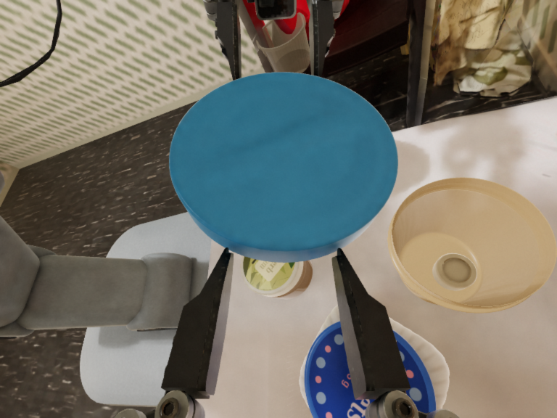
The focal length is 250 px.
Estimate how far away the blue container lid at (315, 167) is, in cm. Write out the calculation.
Physical size ≈ 12.4 cm
Opposite edges: (169, 167), (398, 167)
Size in pixels = 398 − 169 = 229 px
Distance from the camera = focal length × physical size / size in pixels = 250 × 12.4 / 229 = 13.5 cm
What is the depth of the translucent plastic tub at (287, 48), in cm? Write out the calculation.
Physical size ≈ 13.5 cm
Opposite edges: (258, 48), (308, 41)
Size in pixels = √((308 − 258)² + (48 − 41)²) = 50 px
Distance from the camera = focal length × physical size / size in pixels = 250 × 13.5 / 50 = 67.5 cm
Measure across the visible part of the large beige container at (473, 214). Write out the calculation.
Physical size ≈ 13.1 cm
Opposite edges: (451, 309), (492, 181)
Size in pixels = √((492 − 451)² + (309 − 181)²) = 134 px
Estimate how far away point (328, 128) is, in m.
0.148
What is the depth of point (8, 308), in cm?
47.0
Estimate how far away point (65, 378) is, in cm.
110.4
